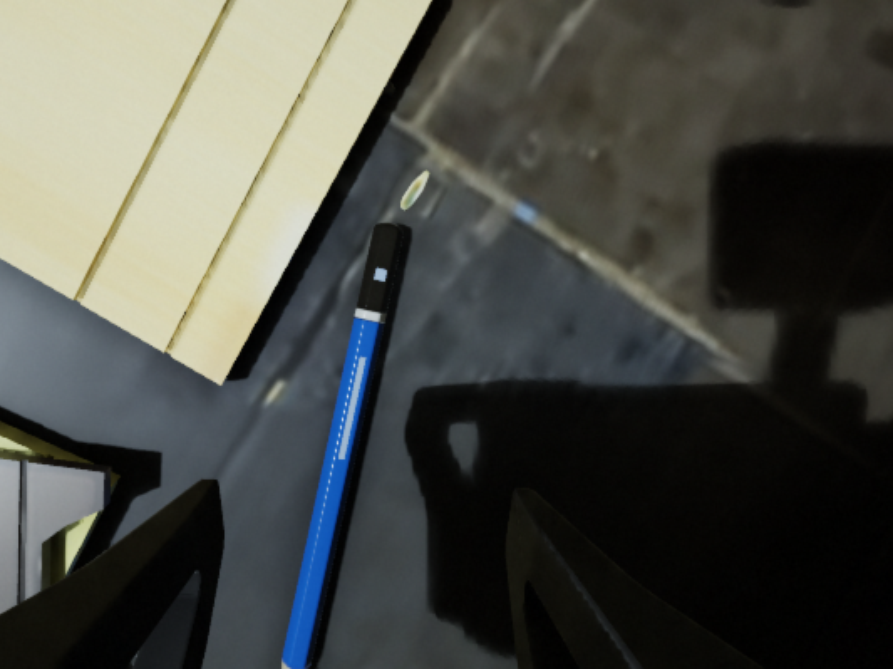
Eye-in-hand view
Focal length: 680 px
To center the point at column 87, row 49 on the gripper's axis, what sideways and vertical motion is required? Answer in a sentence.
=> For a straight-on approach to the point at column 87, row 49, shift the end effector 68mm to the left and 65mm up.
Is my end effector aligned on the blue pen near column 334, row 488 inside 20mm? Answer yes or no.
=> no
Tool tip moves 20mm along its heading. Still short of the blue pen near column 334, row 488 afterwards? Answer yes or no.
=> yes
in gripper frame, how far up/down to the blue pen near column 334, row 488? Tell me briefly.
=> It's 37mm down in the gripper's frame.
